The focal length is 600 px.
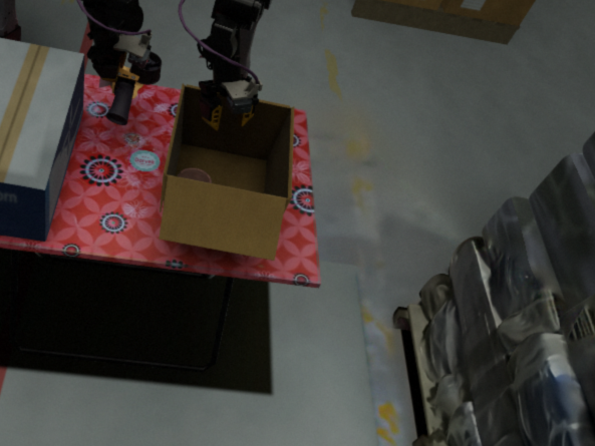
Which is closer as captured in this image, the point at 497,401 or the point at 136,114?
the point at 136,114

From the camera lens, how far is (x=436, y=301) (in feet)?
7.26

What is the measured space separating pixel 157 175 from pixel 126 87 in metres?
0.23

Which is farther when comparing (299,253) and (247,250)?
(299,253)

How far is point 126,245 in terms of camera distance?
1.33 metres

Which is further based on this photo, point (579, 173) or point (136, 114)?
point (579, 173)

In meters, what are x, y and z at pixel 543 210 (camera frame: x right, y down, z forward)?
(0.679, -0.031, 1.808)

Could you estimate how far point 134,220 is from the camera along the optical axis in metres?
1.38

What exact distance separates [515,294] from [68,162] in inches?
49.62

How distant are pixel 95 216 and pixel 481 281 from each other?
119.7 centimetres

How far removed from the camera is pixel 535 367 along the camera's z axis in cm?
158.7

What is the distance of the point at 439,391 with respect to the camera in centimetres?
200.9

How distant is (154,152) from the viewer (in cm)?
153.1

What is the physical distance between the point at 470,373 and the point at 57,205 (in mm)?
1327

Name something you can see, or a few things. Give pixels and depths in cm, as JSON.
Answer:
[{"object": "carton", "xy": [19, 105], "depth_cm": 125.1}]

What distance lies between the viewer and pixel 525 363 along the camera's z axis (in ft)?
5.32

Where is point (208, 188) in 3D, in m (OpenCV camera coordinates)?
(-0.188, -0.071, 1.251)

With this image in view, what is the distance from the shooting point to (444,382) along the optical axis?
2.01 meters
